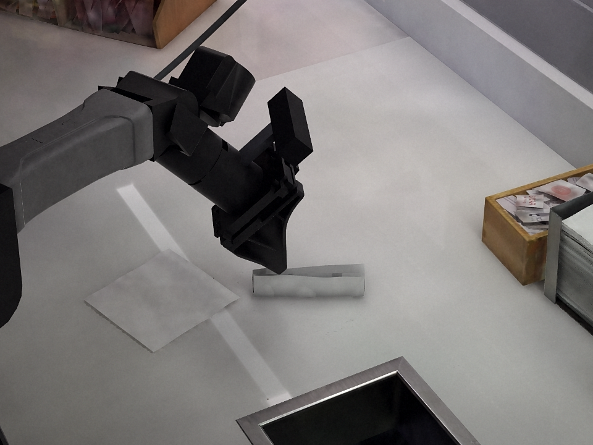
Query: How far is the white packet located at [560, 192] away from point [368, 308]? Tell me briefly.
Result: roughly 0.8 feet
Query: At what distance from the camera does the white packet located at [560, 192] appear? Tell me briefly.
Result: Somewhere near 4.7 feet.
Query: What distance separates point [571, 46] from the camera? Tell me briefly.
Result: Roughly 5.0 feet.
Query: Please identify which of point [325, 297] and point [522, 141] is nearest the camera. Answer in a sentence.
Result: It looks like point [325, 297] is nearer.
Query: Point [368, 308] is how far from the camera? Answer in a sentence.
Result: The depth is 4.5 feet.
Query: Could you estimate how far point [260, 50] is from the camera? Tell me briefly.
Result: Somewhere near 6.0 feet.
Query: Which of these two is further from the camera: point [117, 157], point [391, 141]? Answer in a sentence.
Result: I think point [391, 141].
